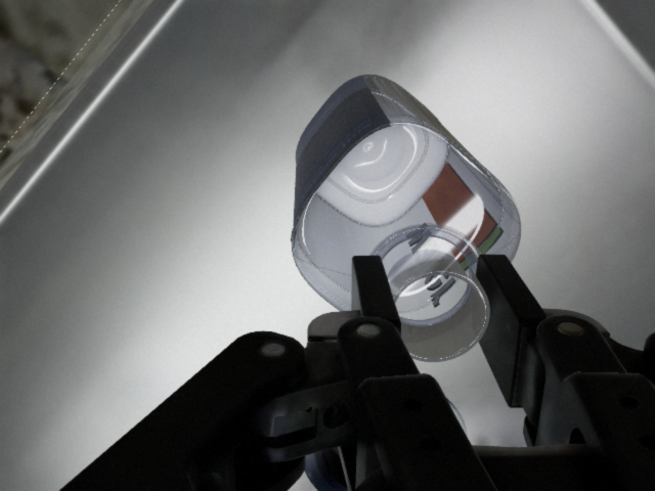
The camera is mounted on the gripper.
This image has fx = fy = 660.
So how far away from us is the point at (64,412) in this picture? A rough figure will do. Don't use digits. Forty-four centimetres.
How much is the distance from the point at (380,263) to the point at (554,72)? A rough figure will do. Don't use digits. Twenty-five centimetres.
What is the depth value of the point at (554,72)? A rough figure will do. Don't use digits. Thirty-six centimetres.
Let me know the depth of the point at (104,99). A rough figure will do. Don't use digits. Thirty-six centimetres.
